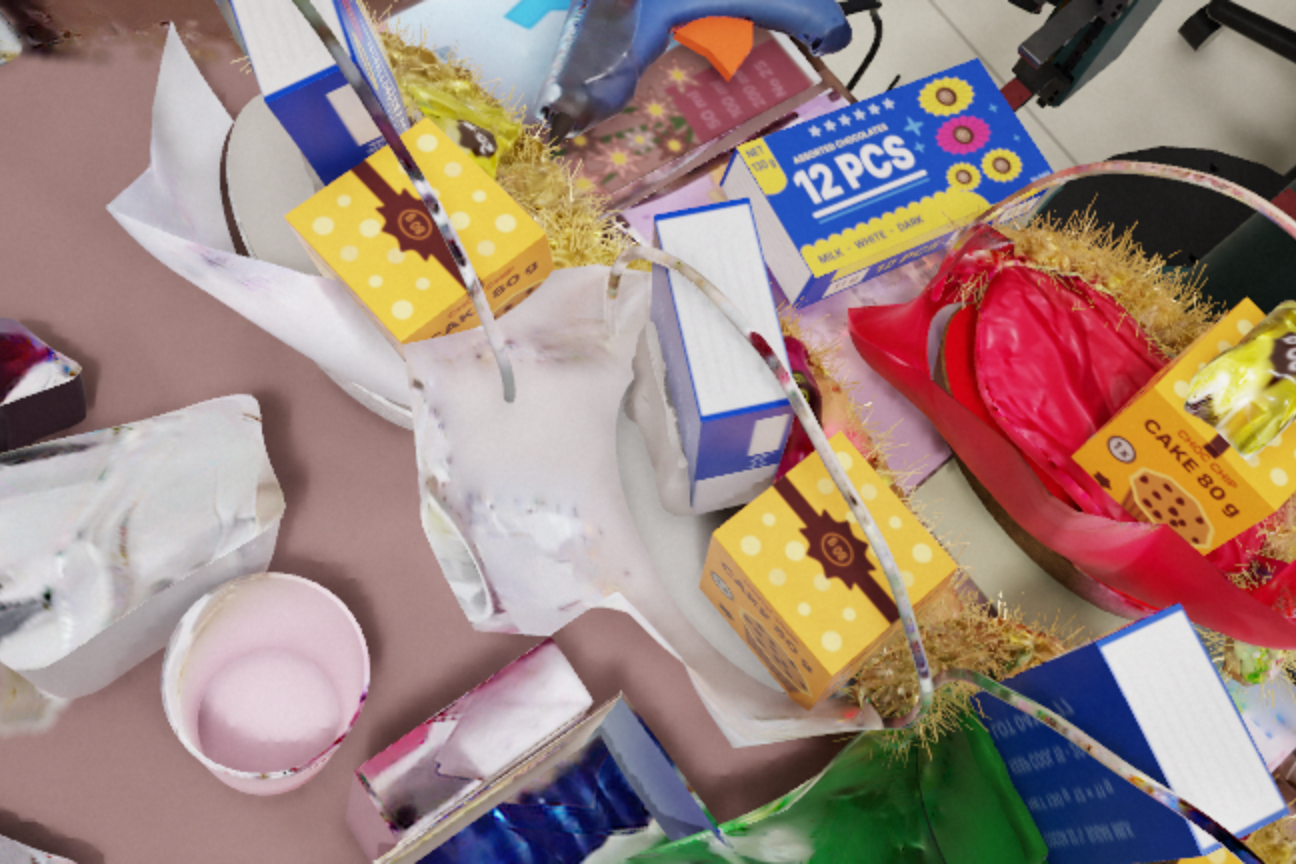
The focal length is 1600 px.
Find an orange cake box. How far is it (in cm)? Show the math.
Location: (1213, 477)
Opposite edges: (1157, 374), (1284, 501)
Size in pixels = √((1284 - 1157)² + (501 - 374)²) = 180 px
Actual size ≈ 8.7 cm
Depth = focal length × actual size / size in pixels = 1600 × 8.7 / 180 = 77.3 cm
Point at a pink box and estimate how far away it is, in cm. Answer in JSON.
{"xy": [503, 709], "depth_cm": 69.9}
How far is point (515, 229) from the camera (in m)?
0.747
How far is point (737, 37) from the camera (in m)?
0.996
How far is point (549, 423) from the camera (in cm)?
79.7
